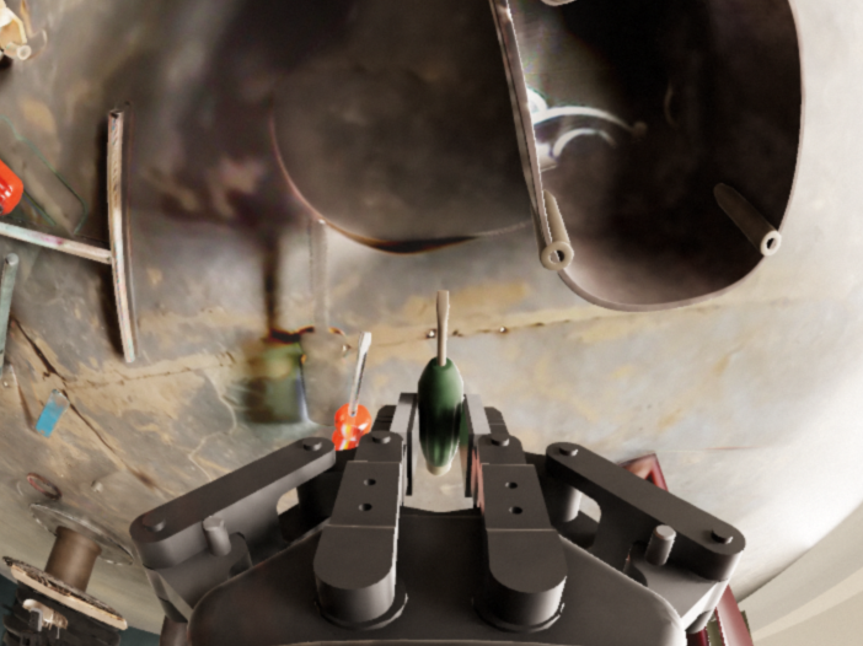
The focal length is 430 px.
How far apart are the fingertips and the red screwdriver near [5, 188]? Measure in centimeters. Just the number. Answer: 29.6
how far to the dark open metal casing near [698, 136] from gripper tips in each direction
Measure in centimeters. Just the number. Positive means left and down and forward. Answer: (-13.4, -12.9, 5.8)
